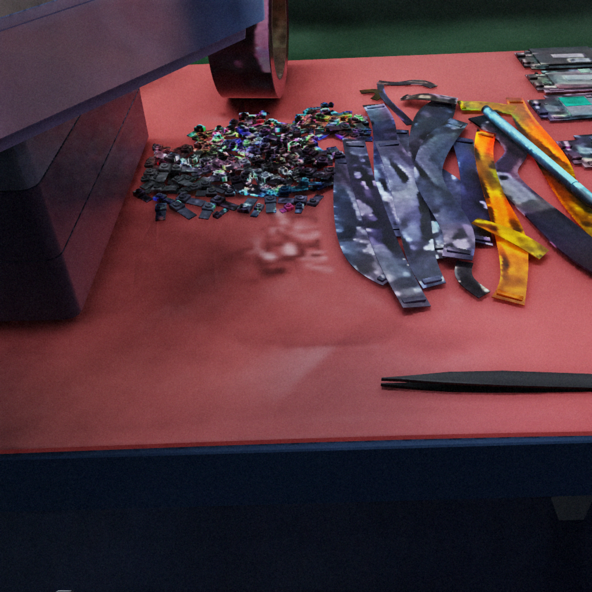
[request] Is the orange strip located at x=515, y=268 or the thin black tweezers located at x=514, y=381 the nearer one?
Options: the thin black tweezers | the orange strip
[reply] the thin black tweezers
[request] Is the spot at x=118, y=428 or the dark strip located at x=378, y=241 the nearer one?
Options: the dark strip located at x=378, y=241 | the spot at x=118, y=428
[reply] the spot at x=118, y=428
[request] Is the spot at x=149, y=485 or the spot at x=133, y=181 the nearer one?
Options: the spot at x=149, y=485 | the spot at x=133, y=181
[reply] the spot at x=149, y=485
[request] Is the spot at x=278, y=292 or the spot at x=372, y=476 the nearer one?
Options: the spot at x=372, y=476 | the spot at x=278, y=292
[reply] the spot at x=372, y=476
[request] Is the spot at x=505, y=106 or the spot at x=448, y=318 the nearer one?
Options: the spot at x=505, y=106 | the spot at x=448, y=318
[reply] the spot at x=448, y=318
